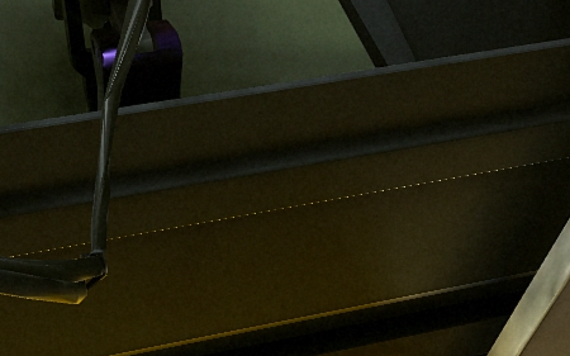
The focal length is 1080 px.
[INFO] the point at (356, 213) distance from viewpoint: 41.7 cm
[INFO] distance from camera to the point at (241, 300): 44.7 cm
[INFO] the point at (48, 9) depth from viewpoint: 54.0 cm
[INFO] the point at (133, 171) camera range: 35.2 cm
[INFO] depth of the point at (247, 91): 33.7 cm
